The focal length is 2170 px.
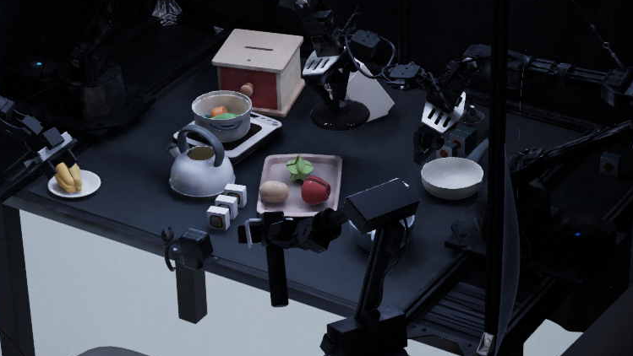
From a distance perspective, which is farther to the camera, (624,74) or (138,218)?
(138,218)

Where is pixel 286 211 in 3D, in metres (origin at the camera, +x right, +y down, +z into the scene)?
(-0.055, 0.062, 4.000)

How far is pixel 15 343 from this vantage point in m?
4.42

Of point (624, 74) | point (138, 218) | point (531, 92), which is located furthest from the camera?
point (531, 92)

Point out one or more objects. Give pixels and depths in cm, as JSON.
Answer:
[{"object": "wooden box", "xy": [266, 62], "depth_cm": 427.9}, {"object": "white frying pan", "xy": [441, 171], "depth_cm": 409.7}, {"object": "dark brown lid", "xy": [329, 119], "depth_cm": 407.4}, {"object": "beige egg", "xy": [277, 194], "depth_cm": 400.1}]

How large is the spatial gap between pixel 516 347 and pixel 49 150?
2.836 ft

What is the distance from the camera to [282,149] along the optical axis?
420.0 cm

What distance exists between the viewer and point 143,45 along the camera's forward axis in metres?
4.59

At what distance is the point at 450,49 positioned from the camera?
434.0 cm

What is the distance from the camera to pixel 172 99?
4380 millimetres

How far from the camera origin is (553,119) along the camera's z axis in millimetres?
4251

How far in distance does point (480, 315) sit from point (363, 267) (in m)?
0.25

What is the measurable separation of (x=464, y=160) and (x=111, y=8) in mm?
743

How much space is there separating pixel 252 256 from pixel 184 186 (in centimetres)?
24.2

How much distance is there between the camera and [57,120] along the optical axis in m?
4.26

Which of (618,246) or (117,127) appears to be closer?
(618,246)

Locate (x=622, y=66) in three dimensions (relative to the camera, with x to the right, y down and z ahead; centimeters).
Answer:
(58.1, -21.3, 411.3)

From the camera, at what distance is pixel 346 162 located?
4.15m
